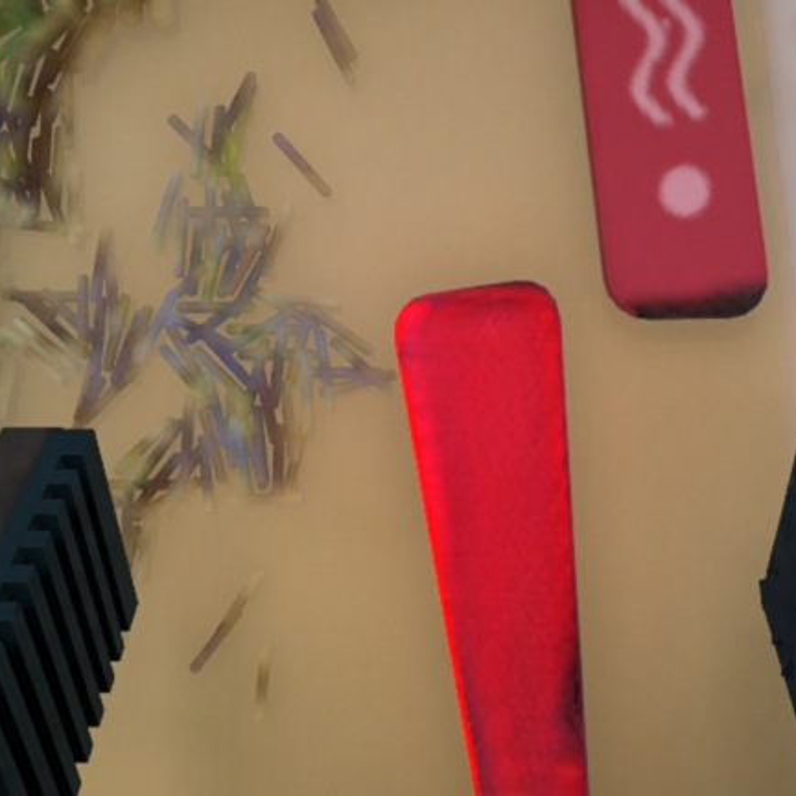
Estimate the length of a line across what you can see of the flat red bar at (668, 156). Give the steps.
True size ≈ 2.1 cm
Edges: (589, 166), (751, 147)
Size in pixels = √((751 − 589)² + (166 − 147)²) = 163 px
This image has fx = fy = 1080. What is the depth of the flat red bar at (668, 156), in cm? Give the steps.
Distance from the camera = focal length × true size / size in pixels = 1080 × 2.1 / 163 = 13.9 cm
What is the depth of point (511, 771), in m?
0.141
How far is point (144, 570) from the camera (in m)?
0.149
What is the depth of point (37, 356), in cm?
14.7
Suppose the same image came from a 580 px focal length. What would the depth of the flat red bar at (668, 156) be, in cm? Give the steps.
Distance from the camera = focal length × true size / size in pixels = 580 × 2.1 / 163 = 7.5 cm
